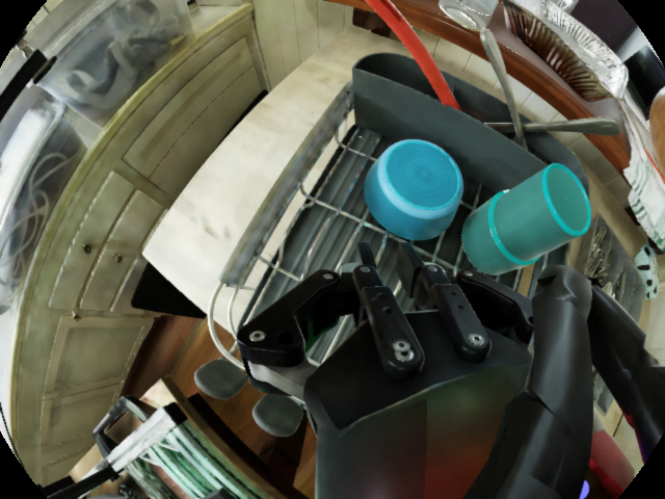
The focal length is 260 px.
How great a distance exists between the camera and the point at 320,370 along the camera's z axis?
7.1 centimetres

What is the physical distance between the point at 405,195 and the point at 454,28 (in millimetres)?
304

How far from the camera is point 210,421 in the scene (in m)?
0.393

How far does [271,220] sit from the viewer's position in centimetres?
26.4

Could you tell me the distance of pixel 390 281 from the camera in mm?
300

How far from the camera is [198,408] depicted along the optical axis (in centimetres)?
39.9

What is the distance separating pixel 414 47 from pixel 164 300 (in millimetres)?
1075

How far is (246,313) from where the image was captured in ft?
0.938

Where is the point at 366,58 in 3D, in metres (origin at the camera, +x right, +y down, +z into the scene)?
(0.036, -0.206, 0.228)

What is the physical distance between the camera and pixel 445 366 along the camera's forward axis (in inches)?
2.75

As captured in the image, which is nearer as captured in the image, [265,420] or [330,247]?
[265,420]

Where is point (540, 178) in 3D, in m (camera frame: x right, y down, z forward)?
(0.169, -0.058, 0.159)

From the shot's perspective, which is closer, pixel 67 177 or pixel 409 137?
pixel 409 137

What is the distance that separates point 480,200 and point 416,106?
0.162m

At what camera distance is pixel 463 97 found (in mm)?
237

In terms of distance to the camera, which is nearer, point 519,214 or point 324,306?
point 324,306

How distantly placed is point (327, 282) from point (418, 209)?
0.165 metres
